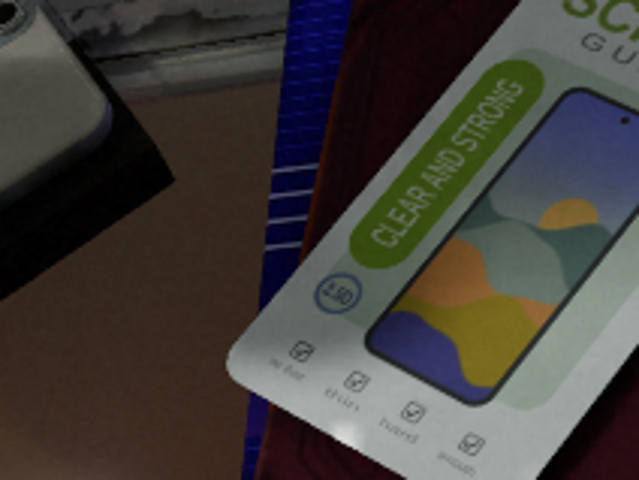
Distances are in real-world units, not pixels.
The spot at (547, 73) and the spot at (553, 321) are 7.6 cm apart.
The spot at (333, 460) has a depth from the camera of 49.7 cm.
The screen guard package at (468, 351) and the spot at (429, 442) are 2.5 cm apart.
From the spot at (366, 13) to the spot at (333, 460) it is 14.0 cm.
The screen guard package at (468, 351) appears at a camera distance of 49.8 cm.
